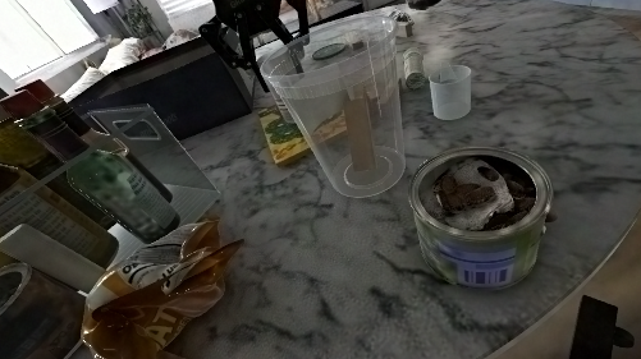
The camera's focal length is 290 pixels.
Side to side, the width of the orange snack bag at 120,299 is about 3 in.
